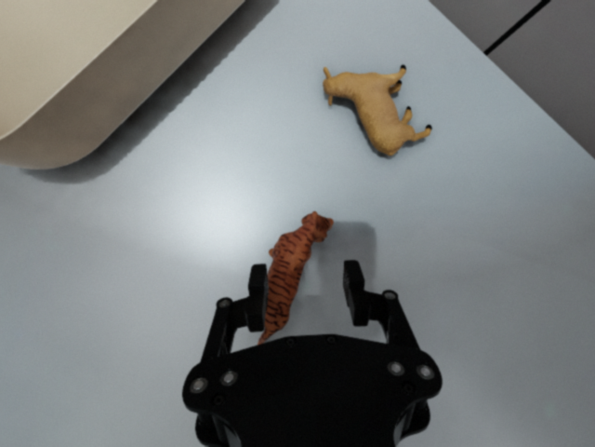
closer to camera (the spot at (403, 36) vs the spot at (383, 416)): spot at (383, 416)
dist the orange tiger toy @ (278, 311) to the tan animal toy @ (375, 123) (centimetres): 16.0
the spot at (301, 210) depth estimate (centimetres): 25.8
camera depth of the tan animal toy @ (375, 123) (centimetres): 23.8
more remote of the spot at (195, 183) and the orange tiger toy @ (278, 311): spot at (195, 183)
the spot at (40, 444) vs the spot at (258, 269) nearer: spot at (258, 269)
